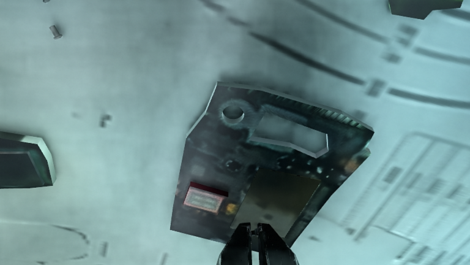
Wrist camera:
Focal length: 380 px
<question>In this picture, the dark rectangular plate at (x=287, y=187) is left of the gripper or right?</question>
<answer>Right, that's it.</answer>
<question>What's the range from the camera to the dark rectangular plate, in cm? Roughly is fine.</question>
<answer>Roughly 13 cm.</answer>
